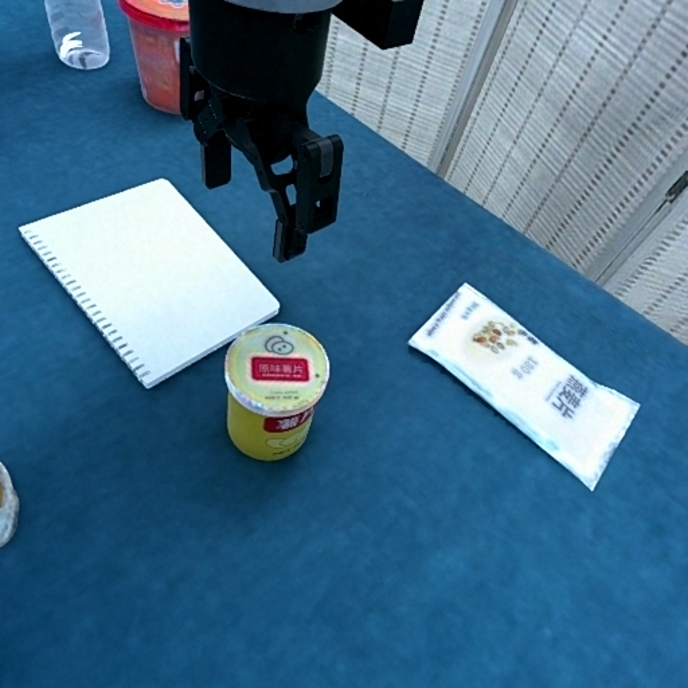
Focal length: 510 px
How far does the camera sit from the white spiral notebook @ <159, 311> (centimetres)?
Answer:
45.1cm.
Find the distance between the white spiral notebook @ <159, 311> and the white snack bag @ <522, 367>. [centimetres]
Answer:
33.9cm.
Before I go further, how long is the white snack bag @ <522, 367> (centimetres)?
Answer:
20.8cm.
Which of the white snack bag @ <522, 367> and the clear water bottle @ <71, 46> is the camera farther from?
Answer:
The clear water bottle.
